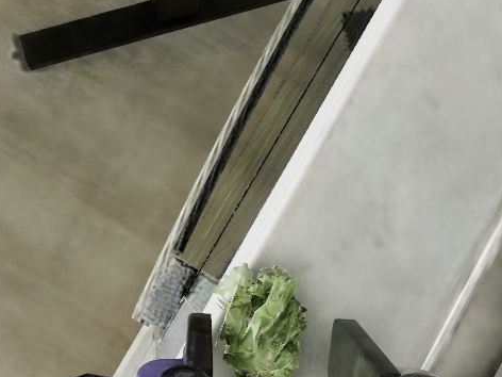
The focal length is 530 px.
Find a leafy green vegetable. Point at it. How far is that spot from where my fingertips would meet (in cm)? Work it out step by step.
Where the fingertips would meet: at (270, 340), depth ≈ 17.0 cm
Leafy green vegetable: at (270, 342), depth ≈ 16.2 cm
Ahead = object depth - fingertip depth = 16.2 - 17.0 = -0.8 cm
Right of the fingertips ≈ -0.1 cm
Down from the fingertips ≈ -0.1 cm
Distance = √(ahead² + right² + down²) = √((-0.8)² + (-0.1)² + (-0.1)²) = 0.8 cm
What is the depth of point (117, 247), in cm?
111.3
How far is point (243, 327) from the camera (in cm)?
16.1
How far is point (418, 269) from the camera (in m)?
0.190
